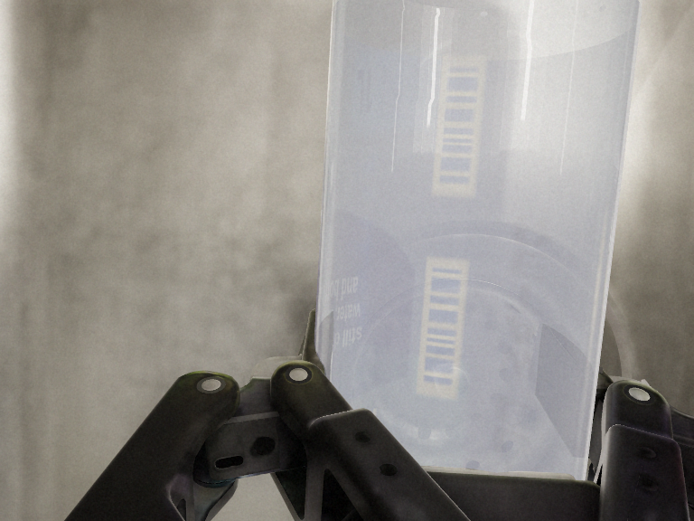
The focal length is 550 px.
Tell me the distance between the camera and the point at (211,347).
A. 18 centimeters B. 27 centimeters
A.
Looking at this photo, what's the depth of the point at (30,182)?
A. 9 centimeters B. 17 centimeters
B.
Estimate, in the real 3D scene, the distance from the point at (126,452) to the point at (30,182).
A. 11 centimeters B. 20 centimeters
A.
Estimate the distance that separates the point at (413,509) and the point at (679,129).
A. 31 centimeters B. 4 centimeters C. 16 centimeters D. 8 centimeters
C.
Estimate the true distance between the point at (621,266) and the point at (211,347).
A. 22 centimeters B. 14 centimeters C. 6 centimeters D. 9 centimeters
B.
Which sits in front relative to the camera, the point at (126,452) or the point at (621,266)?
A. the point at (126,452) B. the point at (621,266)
A.
